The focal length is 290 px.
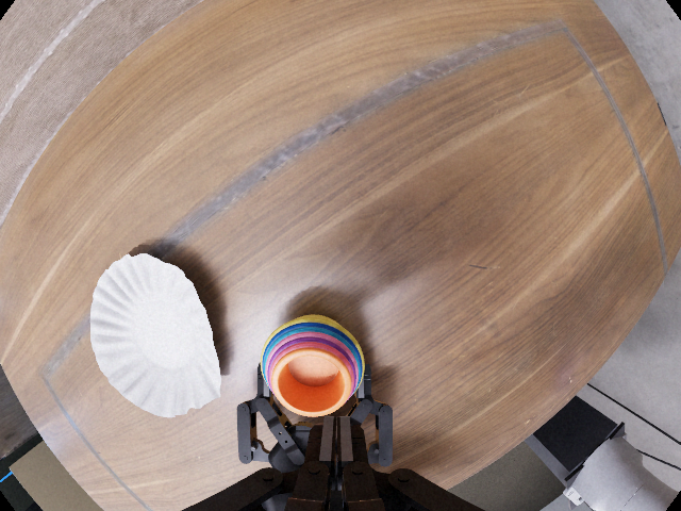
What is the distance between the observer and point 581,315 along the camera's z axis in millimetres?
274

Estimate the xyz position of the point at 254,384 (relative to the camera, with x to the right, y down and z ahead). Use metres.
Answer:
(-0.090, 0.135, 0.268)

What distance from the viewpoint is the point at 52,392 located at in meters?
0.27

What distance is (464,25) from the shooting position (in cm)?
24.5

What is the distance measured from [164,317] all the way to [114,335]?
2.96 inches

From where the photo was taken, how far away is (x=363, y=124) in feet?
0.83

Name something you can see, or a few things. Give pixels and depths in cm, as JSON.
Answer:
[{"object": "orange cup", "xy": [311, 371], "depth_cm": 22.8}, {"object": "reddish-pink cup", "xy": [296, 346], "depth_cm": 19.5}, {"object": "dark blue cup", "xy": [339, 333], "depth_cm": 21.5}, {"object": "white coffee filter", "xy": [150, 314], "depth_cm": 25.9}]

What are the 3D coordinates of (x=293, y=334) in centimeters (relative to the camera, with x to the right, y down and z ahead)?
(-3.5, 5.9, 20.6)

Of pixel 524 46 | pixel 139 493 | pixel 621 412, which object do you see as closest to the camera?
pixel 524 46

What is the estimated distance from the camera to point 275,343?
0.684 ft

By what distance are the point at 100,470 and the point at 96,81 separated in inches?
25.23

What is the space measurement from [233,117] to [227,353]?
0.24 meters

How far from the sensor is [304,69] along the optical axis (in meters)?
0.25

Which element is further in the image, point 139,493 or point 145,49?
point 139,493

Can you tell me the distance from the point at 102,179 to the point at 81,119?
0.12 m

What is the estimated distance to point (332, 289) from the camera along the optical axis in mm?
263

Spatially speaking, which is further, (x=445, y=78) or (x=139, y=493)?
(x=139, y=493)

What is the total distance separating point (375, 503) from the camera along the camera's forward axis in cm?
7.1
